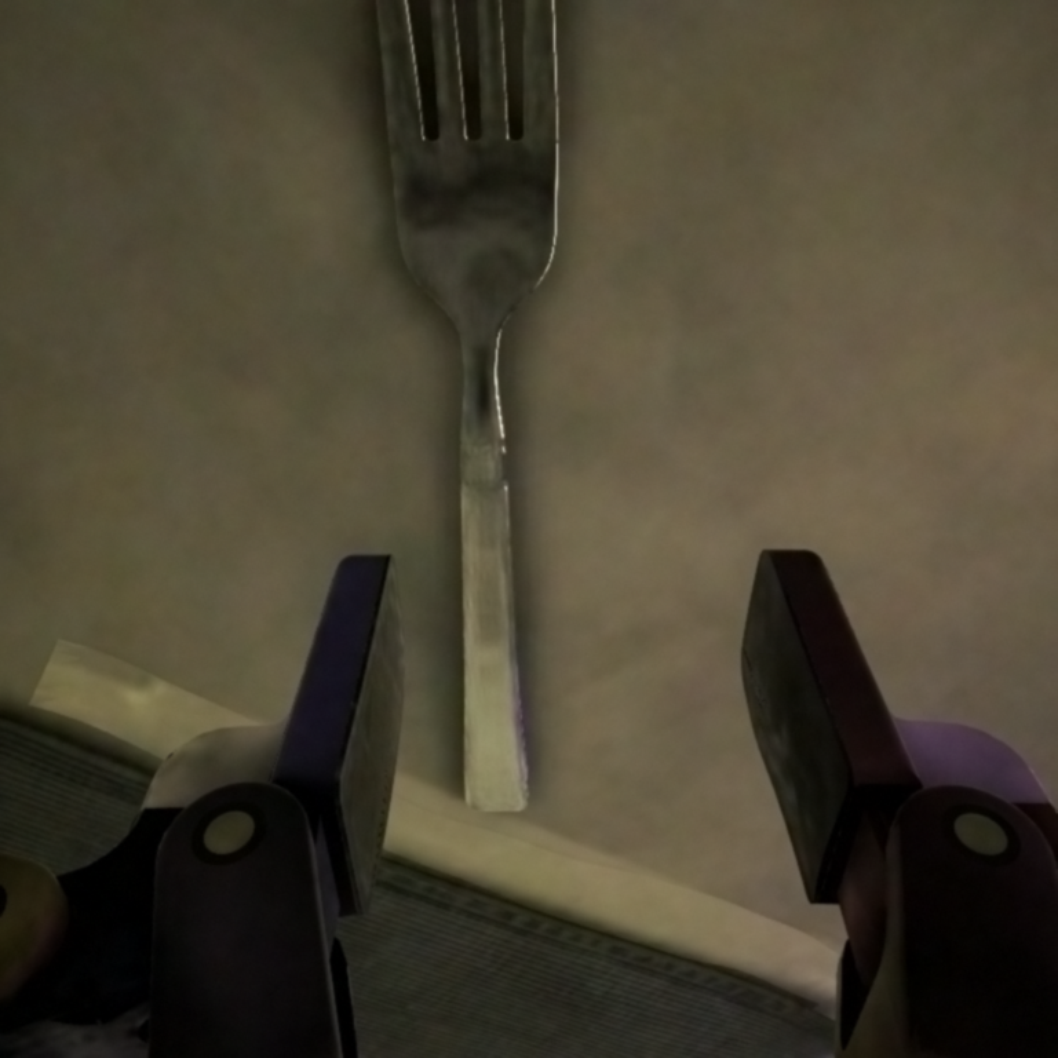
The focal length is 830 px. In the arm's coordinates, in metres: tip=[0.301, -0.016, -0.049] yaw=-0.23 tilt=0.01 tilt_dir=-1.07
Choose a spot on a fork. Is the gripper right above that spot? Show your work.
Fork: pixel (442, 203)
Going straight down, the gripper lands at: (561, 429)
Offset right in the picture: about -0.020 m
Offset up in the picture: about 0.041 m
Picture right, in the arm's axes = (cos(yaw), sin(yaw)) = (cos(-0.23), sin(-0.23)) = (0.974, -0.228)
Picture up, in the arm's axes = (-sin(yaw), cos(yaw)) = (0.228, 0.974)
Move = offset right * picture right + offset up * picture up = -0.020 * (0.974, -0.228) + 0.041 * (0.228, 0.974) = (-0.010, 0.044) m
New position = tip + move = (0.301, -0.016) + (-0.010, 0.044) = (0.291, 0.028) m
Distance to move = sqrt((-0.010)^2 + 0.044^2) = 0.045 m
Lined up (within 0.02 m)? 0.045 >= 0.02, so no
